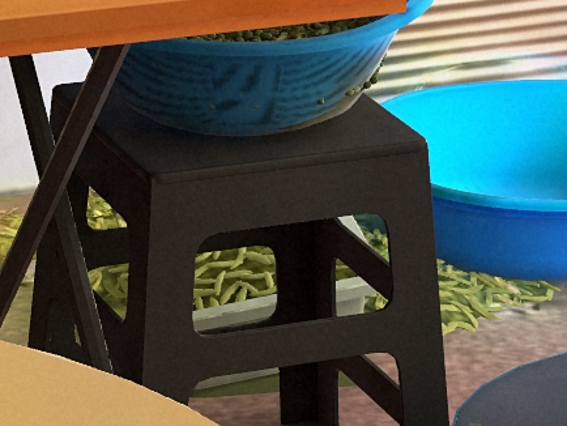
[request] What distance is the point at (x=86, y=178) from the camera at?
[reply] 3.47 m
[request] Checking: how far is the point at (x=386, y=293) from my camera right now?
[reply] 3.58 m
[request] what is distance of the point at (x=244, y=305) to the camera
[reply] 3.87 m
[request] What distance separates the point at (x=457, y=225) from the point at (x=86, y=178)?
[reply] 0.86 m
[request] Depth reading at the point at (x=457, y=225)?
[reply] 4.22 m
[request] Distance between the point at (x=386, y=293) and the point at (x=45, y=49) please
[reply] 0.87 m
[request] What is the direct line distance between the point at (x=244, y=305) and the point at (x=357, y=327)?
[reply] 0.45 m
